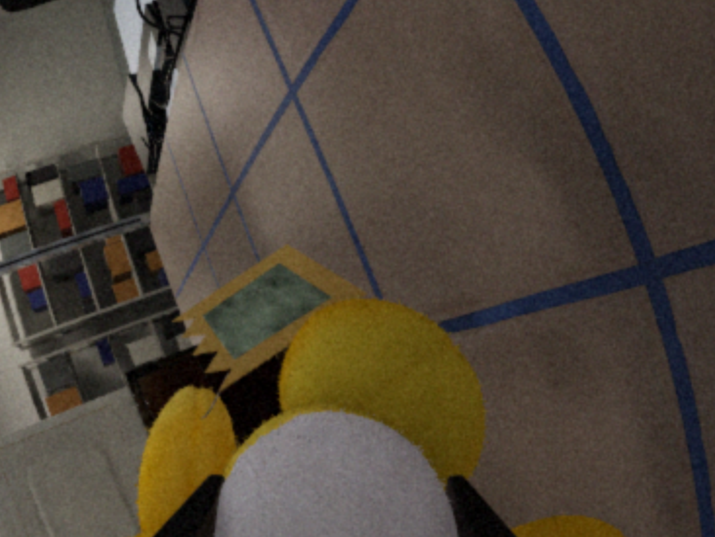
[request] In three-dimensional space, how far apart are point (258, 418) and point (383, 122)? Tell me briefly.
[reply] Roughly 421 millimeters.
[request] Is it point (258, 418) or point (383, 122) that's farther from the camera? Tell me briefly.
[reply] Farther: point (258, 418)
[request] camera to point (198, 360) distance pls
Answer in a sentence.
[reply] It's roughly 625 millimeters from the lens.
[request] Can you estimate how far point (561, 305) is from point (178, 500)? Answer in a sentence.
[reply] That's roughly 215 millimeters.
